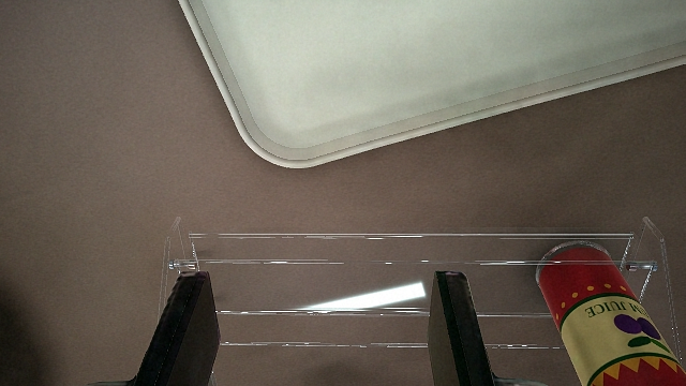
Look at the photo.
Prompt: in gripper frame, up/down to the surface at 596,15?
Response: 29 millimeters up.

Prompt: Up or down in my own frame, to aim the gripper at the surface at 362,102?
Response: Down.

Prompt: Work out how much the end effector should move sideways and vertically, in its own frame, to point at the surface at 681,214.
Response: 220 millimeters right; 93 millimeters down.

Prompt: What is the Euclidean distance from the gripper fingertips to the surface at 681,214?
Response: 301 millimeters.

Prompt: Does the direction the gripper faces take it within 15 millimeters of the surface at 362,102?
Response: No.

